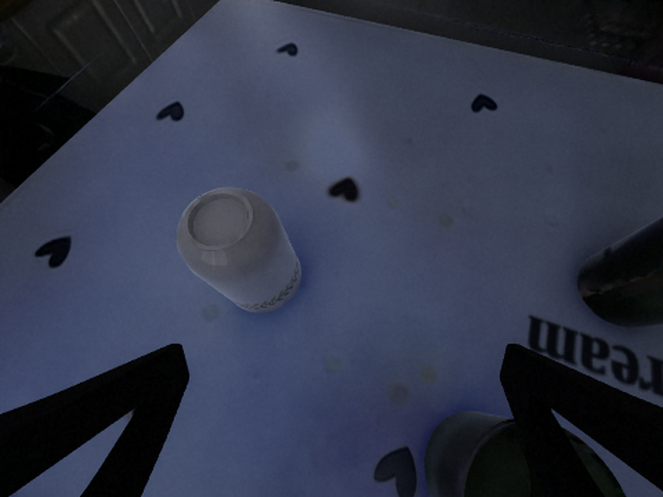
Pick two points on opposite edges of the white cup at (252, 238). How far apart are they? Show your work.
Real size ~ 5.6 cm
Edges: (208, 283), (277, 214)
Size in pixels = sqrt((277 - 208)**2 + (283 - 214)**2) = 98 px
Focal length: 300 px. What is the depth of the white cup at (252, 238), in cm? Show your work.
Depth = focal length * real size / size in pixels = 300 * 5.6 / 98 = 17.1 cm
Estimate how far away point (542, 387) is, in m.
0.075
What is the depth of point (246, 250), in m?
0.164
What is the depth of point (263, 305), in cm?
22.6
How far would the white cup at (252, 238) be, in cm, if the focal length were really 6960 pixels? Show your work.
Depth = focal length * real size / size in pixels = 6960 * 5.6 / 98 = 397.7 cm
